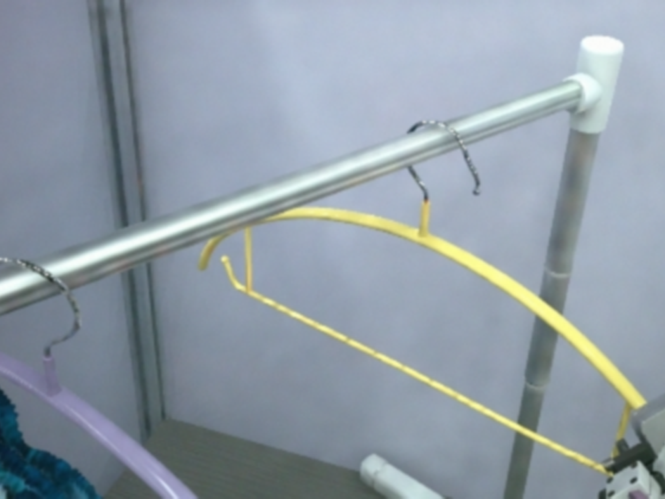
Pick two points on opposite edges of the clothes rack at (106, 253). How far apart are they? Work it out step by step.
Physical size ≈ 1.8 cm
Opposite edges: (239, 190), (250, 224)
Size in pixels = √((250 - 239)² + (224 - 190)²) = 36 px
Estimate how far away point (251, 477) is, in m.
1.019
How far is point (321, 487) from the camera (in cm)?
101.3
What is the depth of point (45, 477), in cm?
46.2
